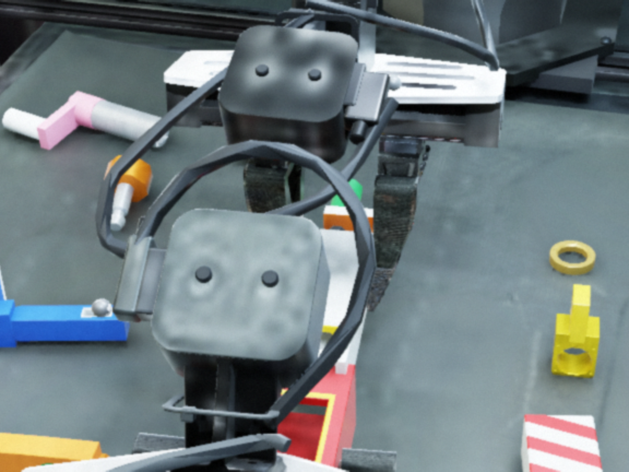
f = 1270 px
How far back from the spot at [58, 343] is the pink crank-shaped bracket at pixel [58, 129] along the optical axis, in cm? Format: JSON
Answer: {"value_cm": 15.4}
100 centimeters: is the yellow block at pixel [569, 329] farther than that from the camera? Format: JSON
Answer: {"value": false}
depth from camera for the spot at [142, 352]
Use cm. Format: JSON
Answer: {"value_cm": 65.2}
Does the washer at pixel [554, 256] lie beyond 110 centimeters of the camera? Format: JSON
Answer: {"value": false}
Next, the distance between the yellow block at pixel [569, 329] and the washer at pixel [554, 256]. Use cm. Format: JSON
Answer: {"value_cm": 9.1}
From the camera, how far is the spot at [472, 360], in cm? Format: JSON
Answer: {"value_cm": 64.0}
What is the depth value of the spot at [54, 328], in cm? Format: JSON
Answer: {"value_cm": 64.9}
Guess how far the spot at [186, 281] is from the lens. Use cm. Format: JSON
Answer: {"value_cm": 37.9}
